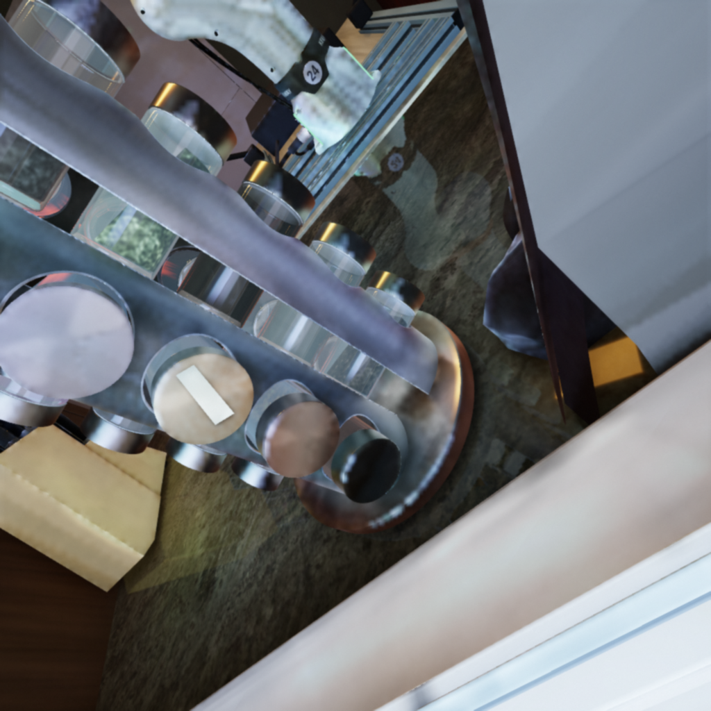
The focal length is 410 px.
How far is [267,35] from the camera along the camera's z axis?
0.672 m

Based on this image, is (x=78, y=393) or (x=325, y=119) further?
(x=325, y=119)

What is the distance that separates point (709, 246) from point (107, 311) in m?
0.210

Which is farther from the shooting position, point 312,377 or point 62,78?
point 312,377

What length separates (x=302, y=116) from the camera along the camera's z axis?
0.784m

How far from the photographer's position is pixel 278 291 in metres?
0.227

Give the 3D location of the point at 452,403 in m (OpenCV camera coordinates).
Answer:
(0.067, 0.033, 0.288)

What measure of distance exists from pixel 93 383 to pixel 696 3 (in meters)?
0.205

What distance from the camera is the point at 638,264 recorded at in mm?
134

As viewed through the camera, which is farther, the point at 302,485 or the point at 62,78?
the point at 302,485

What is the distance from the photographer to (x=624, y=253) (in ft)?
0.431

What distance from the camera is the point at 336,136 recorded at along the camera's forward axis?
79.0 centimetres

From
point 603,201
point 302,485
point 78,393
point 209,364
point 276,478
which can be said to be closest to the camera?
point 603,201

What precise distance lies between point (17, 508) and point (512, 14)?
2.339 ft

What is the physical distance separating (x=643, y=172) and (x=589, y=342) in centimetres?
16.1

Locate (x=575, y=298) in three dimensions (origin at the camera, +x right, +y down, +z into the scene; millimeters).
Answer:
(118, -30, 221)

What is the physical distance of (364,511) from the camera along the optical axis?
0.987ft

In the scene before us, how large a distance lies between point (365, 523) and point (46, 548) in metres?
0.532

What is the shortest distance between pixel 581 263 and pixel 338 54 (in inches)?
31.26

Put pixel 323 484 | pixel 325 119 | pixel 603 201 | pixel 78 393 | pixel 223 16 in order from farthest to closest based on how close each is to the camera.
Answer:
1. pixel 325 119
2. pixel 223 16
3. pixel 323 484
4. pixel 78 393
5. pixel 603 201

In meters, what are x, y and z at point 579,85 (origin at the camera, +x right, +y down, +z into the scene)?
(0.052, -0.063, 0.096)

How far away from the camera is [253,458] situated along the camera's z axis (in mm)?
245

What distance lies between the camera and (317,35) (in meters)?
0.706
